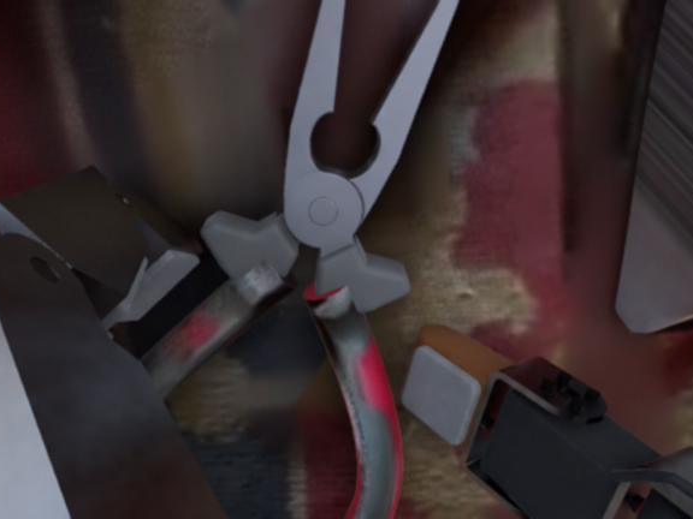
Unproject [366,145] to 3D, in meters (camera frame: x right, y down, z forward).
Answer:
(0.006, -0.033, 0.176)

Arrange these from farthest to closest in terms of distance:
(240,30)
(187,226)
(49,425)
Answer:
(187,226)
(240,30)
(49,425)

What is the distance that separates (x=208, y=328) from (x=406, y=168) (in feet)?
0.247

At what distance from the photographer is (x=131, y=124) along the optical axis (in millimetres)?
170

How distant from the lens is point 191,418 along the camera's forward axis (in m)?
0.209

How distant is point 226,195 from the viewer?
0.589 ft

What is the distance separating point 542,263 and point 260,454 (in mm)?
118

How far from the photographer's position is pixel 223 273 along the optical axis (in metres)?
0.189

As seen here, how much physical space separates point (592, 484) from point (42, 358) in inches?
5.13

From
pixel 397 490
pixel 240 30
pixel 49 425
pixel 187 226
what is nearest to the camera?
pixel 49 425

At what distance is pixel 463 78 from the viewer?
0.557 feet

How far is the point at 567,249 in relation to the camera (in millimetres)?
191

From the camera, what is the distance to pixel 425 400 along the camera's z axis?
184 millimetres

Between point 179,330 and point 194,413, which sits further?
point 194,413

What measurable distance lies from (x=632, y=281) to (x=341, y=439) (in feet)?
0.358

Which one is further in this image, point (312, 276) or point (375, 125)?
point (312, 276)

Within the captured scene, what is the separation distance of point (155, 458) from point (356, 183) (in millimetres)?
112

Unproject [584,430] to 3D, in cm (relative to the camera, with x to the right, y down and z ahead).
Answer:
(6.0, 4.3, 15.4)

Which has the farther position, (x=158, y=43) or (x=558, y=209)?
(x=558, y=209)

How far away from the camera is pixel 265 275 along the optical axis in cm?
17.1

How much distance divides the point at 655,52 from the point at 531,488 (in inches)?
4.85

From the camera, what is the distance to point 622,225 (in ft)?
0.617

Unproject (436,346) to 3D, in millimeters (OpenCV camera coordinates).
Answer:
(27, 26, 184)
